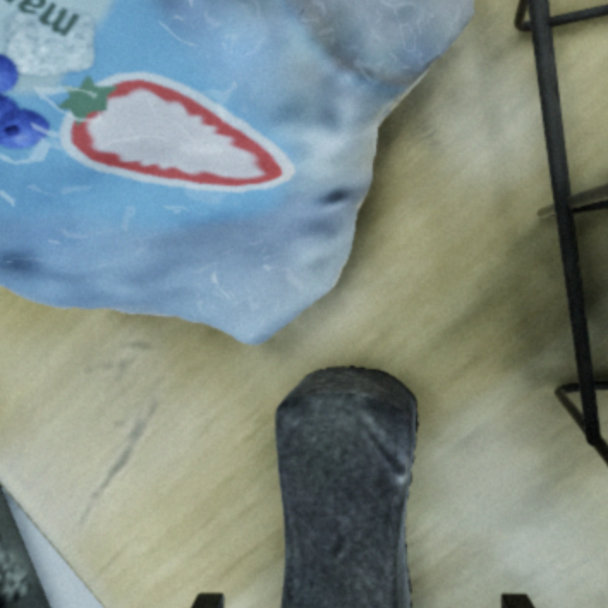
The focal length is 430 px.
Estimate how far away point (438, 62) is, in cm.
16.4
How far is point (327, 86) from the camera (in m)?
0.12
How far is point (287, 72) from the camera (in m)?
0.12
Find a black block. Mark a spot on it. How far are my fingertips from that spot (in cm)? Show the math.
Where the fingertips would meet: at (361, 606), depth ≈ 13.0 cm
Black block: at (349, 421), depth ≈ 15.1 cm
Forward = object depth - fingertip depth = 15.1 - 13.0 = 2.1 cm
Right of the fingertips ≈ -0.4 cm
Down from the fingertips ≈ -5.0 cm
Total distance = √(forward² + right² + down²) = √(2.1² + (-0.4)² + (-5.0)²) = 5.4 cm
